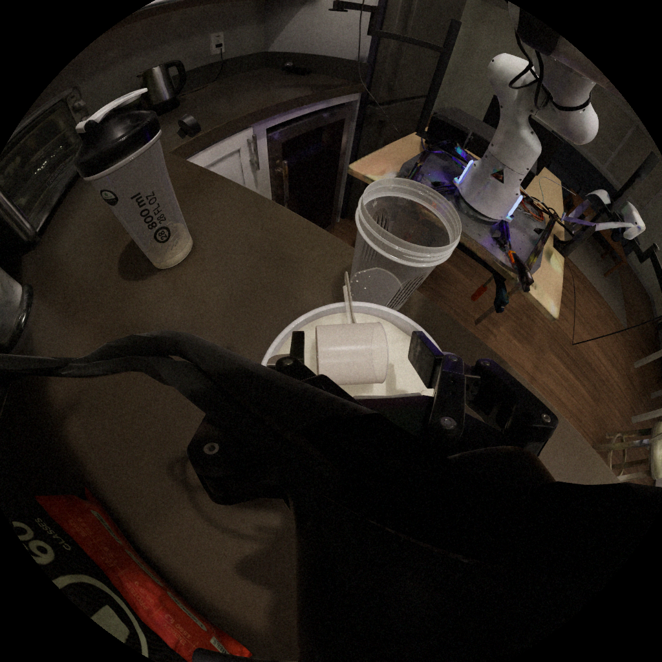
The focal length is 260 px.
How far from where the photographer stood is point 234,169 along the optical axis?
0.64 metres

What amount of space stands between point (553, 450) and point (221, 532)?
17.08 inches

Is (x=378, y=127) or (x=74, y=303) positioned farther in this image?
(x=378, y=127)

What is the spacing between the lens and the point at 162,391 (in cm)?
23.7

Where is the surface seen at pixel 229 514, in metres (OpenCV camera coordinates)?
(-0.101, 0.182, 0.198)

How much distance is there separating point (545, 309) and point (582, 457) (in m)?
0.38

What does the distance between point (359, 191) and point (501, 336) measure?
124.8cm

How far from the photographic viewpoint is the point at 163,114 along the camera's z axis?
539mm

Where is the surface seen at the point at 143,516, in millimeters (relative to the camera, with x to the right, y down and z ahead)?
(-206, 205, 178)

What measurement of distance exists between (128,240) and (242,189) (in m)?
0.21

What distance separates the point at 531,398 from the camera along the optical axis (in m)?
0.09

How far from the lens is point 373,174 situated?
0.58 meters

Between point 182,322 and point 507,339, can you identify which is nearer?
point 182,322

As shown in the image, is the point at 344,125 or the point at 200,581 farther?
the point at 344,125

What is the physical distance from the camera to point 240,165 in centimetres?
64.8

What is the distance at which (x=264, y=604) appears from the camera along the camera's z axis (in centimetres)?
15.6

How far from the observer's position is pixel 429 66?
81.3 cm
